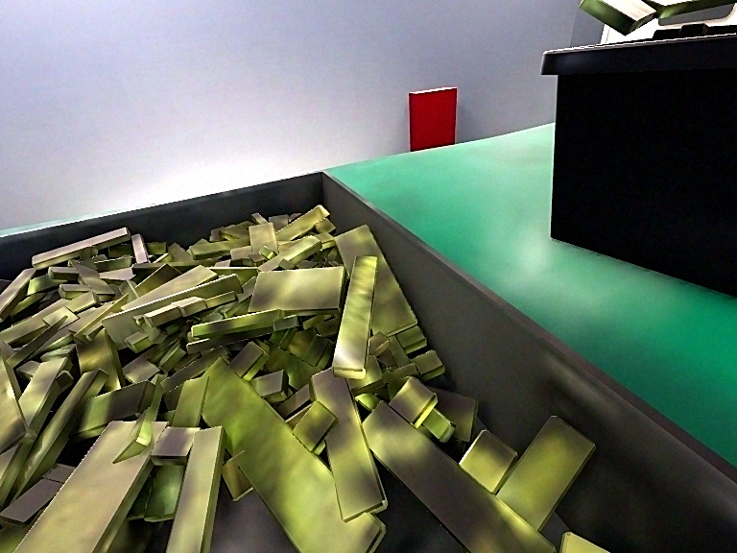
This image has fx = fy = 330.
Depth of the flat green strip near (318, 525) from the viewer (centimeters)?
5.8
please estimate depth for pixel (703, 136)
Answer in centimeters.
10.9
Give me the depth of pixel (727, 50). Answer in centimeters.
9.3
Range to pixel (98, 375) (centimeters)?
8.6
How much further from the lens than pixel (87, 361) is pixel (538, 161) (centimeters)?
19.6
